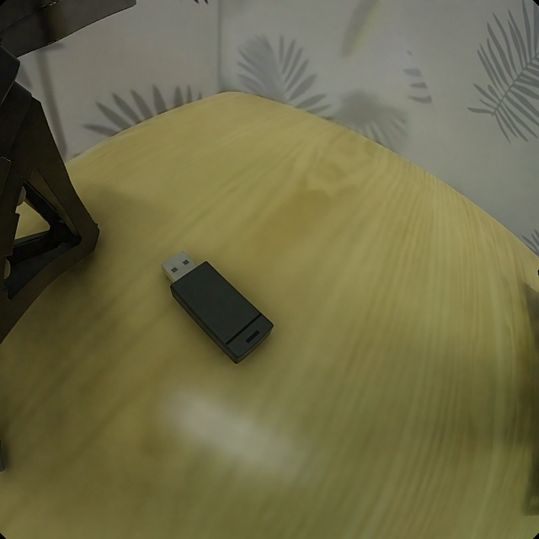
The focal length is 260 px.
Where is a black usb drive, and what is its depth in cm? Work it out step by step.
Pixel: (199, 301)
Opposite edges: (194, 320), (230, 284)
Apparent span = sqrt((230 - 194)**2 + (320 - 284)**2) = 51 px
Real span ~ 2.0 cm
Distance from the camera = focal length * real span / apparent span = 260 * 2.0 / 51 = 10.2 cm
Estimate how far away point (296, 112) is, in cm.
25.4
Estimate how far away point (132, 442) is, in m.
0.067
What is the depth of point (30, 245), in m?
0.081
